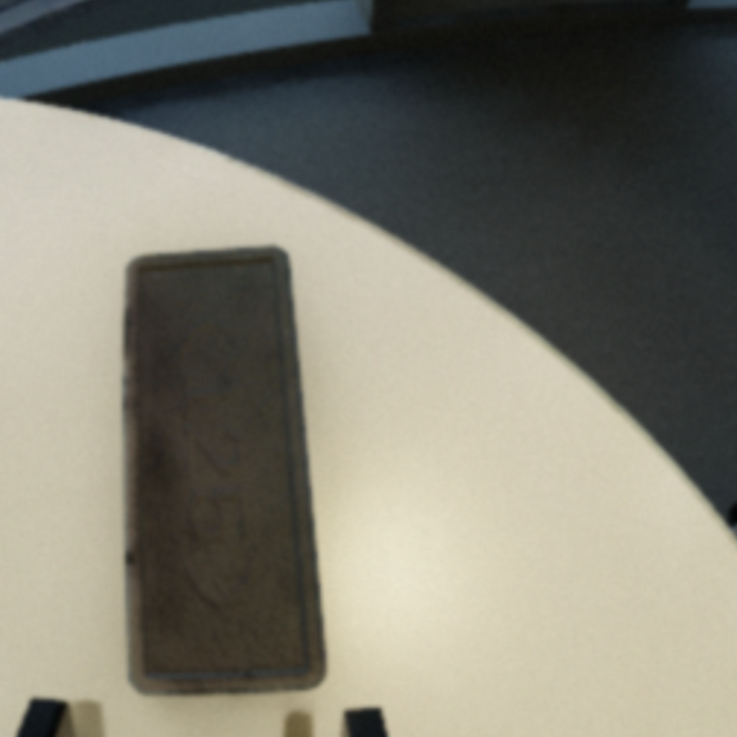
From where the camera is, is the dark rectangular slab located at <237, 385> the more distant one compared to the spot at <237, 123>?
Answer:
No
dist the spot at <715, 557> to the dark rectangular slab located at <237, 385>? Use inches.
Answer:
6.5 inches
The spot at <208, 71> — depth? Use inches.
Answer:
63.6 inches
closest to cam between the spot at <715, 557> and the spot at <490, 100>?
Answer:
The spot at <715, 557>
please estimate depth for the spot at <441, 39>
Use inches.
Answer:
68.6 inches
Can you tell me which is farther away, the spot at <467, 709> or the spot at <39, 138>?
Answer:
The spot at <39, 138>
